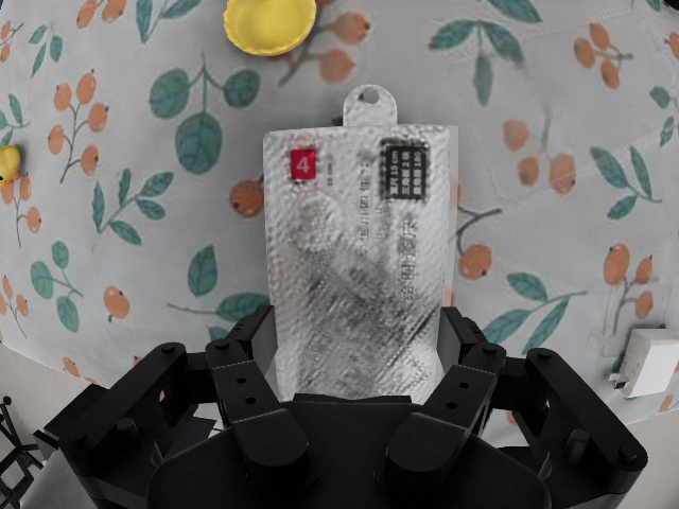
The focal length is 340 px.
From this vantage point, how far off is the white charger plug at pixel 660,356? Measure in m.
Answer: 0.162 meters from the camera.
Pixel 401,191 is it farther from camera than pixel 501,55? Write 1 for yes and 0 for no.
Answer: 0
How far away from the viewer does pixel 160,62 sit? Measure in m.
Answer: Close to 0.164 meters.
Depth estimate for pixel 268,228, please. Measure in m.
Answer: Close to 0.139 meters.
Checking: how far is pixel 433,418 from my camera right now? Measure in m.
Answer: Pixel 433,418 sits about 0.065 meters away.
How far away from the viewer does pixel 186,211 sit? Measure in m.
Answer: Its depth is about 0.186 meters.
